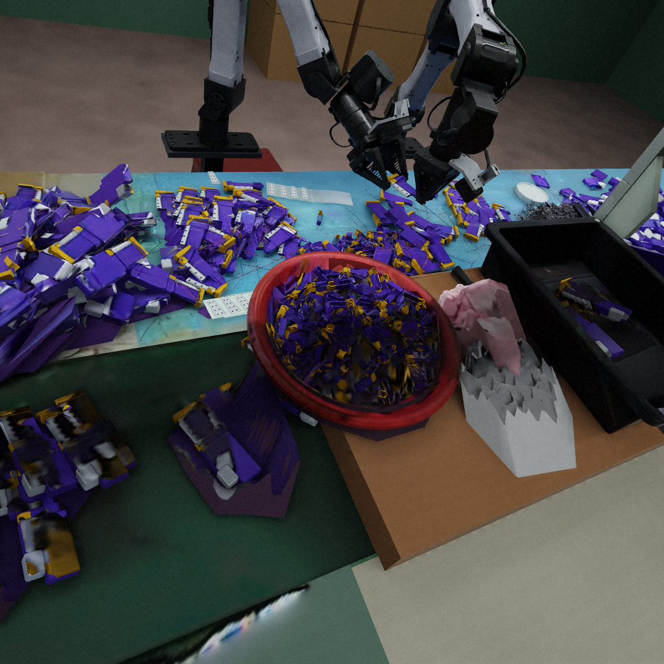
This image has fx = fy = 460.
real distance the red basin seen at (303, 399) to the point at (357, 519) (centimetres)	17.4
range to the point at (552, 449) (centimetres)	64.5
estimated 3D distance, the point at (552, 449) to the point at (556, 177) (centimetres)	108.2
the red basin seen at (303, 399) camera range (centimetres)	56.9
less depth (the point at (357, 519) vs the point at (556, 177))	point at (357, 519)
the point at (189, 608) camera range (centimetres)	48.7
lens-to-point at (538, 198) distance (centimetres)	127.8
